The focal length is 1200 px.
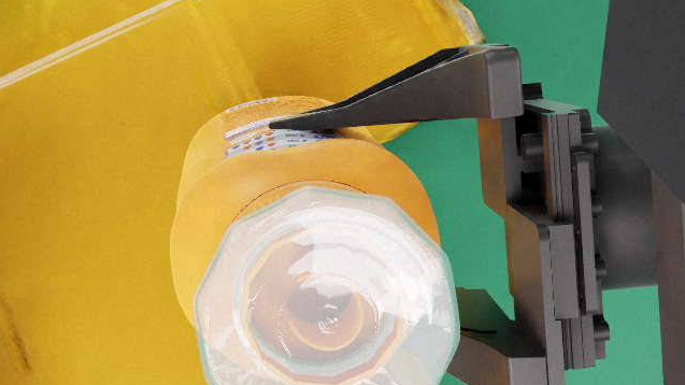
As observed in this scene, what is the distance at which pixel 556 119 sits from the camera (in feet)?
1.20

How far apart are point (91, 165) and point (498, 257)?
0.21m

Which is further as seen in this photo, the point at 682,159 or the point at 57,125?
the point at 57,125

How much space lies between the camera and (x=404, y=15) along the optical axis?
2.120ft

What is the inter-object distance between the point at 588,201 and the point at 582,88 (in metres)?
0.29

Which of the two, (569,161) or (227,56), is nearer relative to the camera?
(569,161)

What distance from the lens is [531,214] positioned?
38.6 centimetres

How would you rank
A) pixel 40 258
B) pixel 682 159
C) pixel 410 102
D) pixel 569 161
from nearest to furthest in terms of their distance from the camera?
1. pixel 682 159
2. pixel 569 161
3. pixel 410 102
4. pixel 40 258

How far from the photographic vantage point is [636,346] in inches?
24.26

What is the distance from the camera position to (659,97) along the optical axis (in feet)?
0.51

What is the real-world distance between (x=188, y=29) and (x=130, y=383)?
7.36 inches

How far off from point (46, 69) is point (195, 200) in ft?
0.99

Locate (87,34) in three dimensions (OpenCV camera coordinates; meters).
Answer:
(-0.136, -0.084, 0.634)

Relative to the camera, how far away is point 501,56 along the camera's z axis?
0.36m

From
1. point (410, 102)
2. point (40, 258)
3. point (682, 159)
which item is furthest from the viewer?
point (40, 258)

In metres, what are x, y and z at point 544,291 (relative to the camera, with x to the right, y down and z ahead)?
(0.061, 0.030, 0.366)

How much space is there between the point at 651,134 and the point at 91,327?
47.5cm

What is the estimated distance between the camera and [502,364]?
0.37m

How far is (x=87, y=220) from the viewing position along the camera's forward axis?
609 millimetres

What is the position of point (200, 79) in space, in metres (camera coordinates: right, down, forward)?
(-0.075, -0.060, 0.628)

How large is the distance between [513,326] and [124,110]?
289 mm

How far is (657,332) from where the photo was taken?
618mm

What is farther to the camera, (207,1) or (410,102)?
(207,1)
